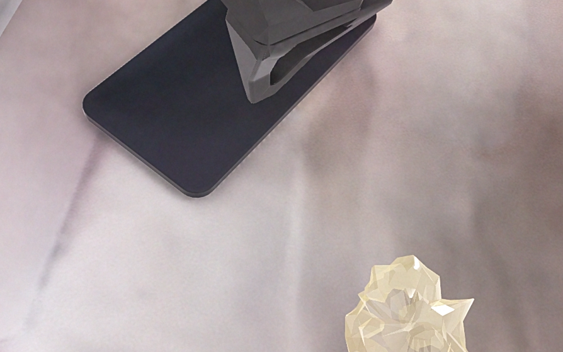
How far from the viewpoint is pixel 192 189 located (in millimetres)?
264

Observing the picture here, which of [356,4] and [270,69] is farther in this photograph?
[270,69]

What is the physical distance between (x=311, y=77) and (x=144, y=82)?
0.087 meters

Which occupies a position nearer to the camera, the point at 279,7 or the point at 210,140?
the point at 279,7

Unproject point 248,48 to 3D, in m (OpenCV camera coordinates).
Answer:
(-0.011, -0.043, 0.189)

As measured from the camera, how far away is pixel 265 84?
24.4 cm

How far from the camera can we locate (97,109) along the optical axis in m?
0.279

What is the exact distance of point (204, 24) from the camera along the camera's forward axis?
1.029 feet

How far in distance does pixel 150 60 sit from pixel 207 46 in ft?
0.103

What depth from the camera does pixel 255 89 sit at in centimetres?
24.4

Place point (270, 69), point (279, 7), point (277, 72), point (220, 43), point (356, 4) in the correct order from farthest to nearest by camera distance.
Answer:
point (220, 43)
point (277, 72)
point (270, 69)
point (356, 4)
point (279, 7)

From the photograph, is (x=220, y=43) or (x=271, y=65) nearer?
(x=271, y=65)

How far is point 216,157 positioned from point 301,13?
10.8 cm

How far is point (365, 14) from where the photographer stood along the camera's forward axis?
8.28 inches

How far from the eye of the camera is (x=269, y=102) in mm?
293

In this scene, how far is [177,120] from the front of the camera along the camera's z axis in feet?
0.923

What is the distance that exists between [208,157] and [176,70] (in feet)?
0.181

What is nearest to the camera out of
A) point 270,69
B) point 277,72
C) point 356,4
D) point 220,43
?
point 356,4

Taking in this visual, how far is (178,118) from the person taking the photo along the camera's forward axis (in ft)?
0.925

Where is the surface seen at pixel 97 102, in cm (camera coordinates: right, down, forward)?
(-9.1, -3.6, 28.1)

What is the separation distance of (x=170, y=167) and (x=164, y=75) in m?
0.055

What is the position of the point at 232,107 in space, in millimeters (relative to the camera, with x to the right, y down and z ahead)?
(-25, -35, 289)
